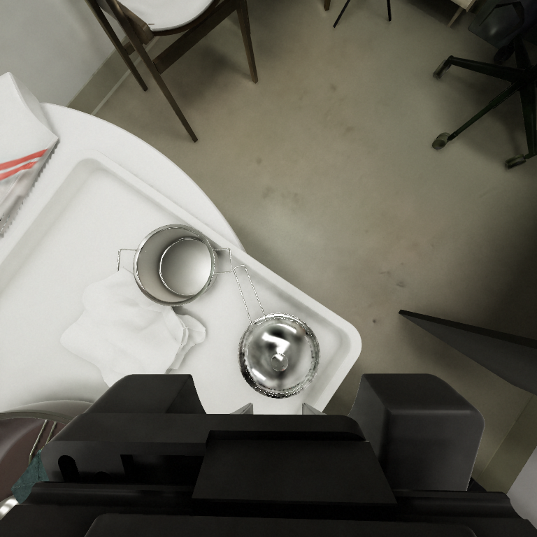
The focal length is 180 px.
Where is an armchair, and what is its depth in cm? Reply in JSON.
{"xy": [153, 24], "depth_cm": 59.3}
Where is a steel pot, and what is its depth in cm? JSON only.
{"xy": [177, 259], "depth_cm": 25.0}
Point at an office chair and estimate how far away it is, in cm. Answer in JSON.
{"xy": [523, 73], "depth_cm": 84.6}
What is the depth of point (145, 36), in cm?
60.0
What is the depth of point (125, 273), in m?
0.208
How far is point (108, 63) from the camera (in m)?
0.974
